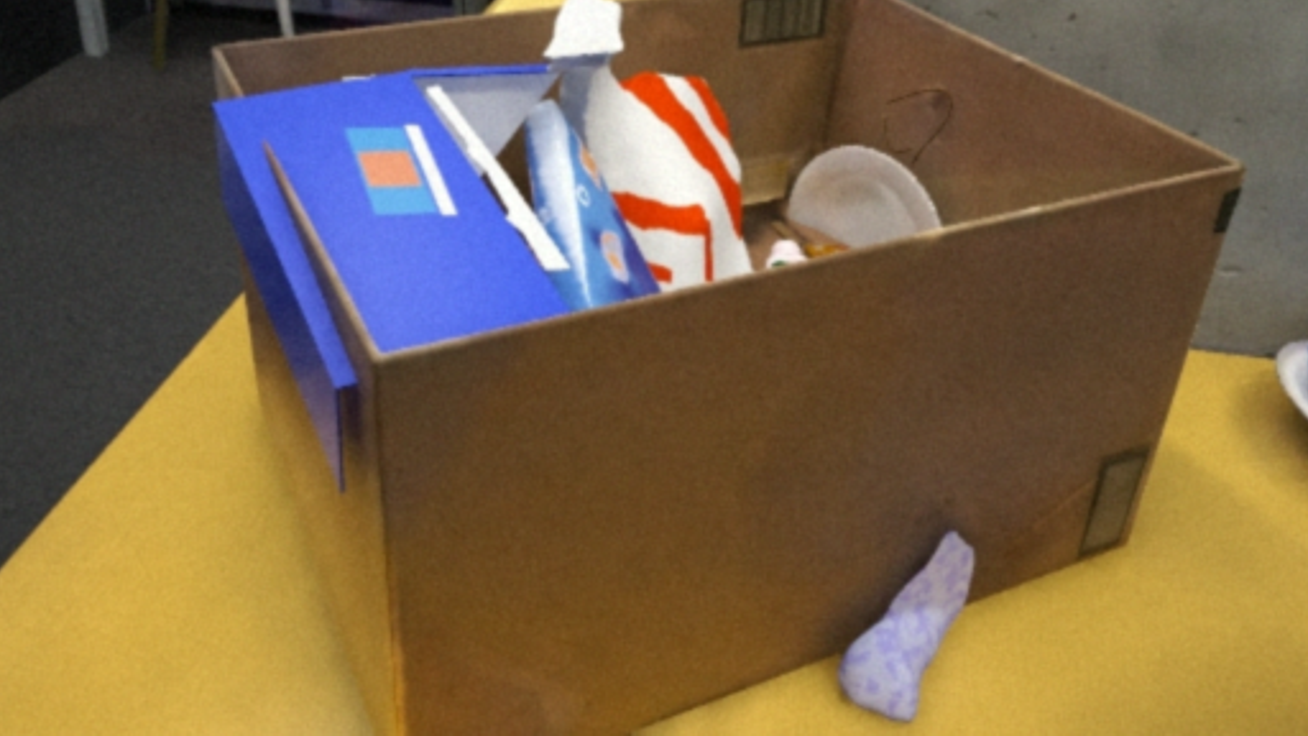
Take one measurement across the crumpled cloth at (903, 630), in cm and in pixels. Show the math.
Actual size: about 10.1 cm
Endpoints: (868, 710), (946, 534)
Apparent size = sqrt((946 - 868)^2 + (710 - 534)^2) = 193 px
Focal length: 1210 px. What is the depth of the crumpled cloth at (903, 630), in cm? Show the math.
Depth = focal length * actual size / apparent size = 1210 * 10.1 / 193 = 63.3 cm
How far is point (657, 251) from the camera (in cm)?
74.5
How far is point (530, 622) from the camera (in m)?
0.553
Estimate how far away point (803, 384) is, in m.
0.561
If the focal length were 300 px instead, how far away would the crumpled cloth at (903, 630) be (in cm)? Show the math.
Depth = focal length * actual size / apparent size = 300 * 10.1 / 193 = 15.7 cm
